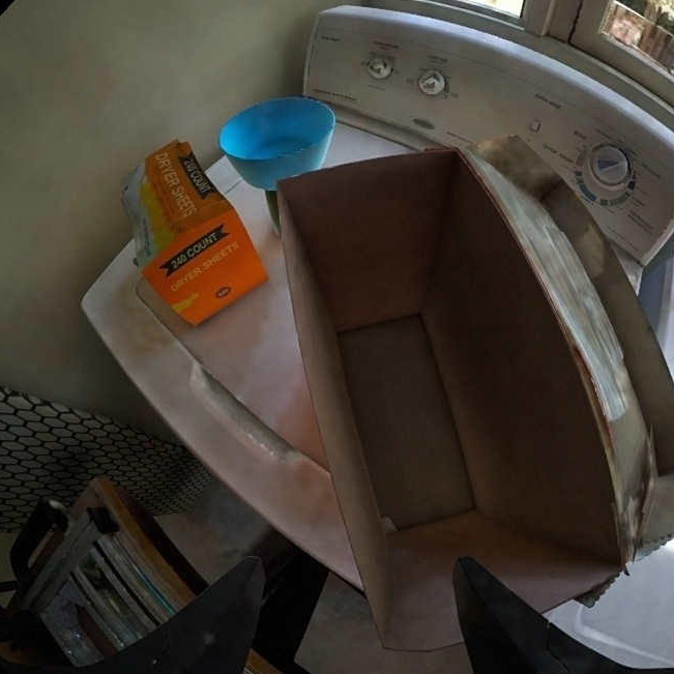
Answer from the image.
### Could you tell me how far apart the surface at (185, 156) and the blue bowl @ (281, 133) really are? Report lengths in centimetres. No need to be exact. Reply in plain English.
The surface at (185, 156) and the blue bowl @ (281, 133) sit about 11 centimeters from each other.

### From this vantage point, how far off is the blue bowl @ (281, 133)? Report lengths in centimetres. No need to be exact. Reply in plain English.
The blue bowl @ (281, 133) appears at a camera distance of 33 centimeters.

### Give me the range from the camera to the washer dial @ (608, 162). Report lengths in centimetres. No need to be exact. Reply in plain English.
The z-distance from the camera to the washer dial @ (608, 162) is 29 centimeters.

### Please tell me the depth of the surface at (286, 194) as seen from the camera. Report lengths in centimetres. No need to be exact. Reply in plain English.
Seen from the camera, the surface at (286, 194) lies at a depth of 17 centimeters.

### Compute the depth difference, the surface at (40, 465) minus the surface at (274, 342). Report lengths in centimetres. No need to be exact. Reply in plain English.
Behind the surface at (274, 342), at a greater camera distance, sits the surface at (40, 465), by 10 centimeters.

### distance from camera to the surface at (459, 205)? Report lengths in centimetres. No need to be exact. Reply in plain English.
Seen from the camera, the surface at (459, 205) lies at a depth of 18 centimeters.

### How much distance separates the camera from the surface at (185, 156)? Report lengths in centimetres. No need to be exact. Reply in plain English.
From where the picture was taken, the surface at (185, 156) is about 32 centimeters away.

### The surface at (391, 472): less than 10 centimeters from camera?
No

